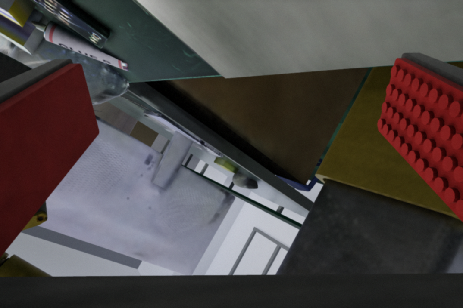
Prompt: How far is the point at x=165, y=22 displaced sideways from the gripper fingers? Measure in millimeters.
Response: It comes to 59 mm to the left.

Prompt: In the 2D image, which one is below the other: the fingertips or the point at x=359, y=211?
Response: In the 2D image, the point at x=359, y=211 is below the fingertips.

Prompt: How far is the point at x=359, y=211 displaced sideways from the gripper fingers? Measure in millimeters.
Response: It comes to 107 mm to the right.

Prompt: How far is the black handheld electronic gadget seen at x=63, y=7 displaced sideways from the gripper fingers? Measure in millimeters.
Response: It comes to 197 mm to the left.

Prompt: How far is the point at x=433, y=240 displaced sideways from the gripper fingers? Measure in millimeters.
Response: It comes to 138 mm to the right.

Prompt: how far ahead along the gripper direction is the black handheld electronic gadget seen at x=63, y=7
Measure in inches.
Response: Around 12.2 in forward.

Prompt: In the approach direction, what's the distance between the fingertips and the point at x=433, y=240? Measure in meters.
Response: Roughly 0.054 m.

